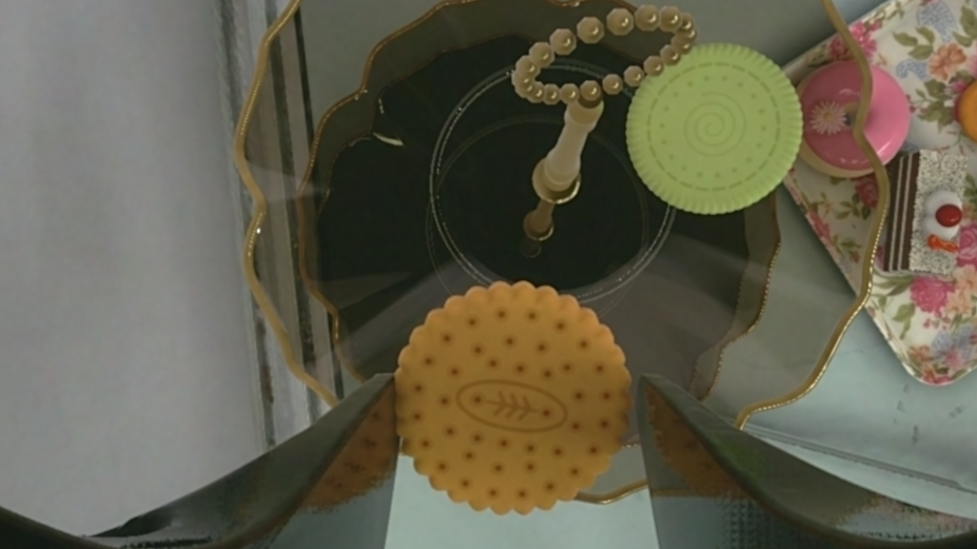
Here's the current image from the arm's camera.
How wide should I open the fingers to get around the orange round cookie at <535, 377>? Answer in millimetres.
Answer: Approx. 47 millimeters.
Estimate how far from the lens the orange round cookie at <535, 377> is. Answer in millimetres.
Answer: Approx. 141 millimeters.
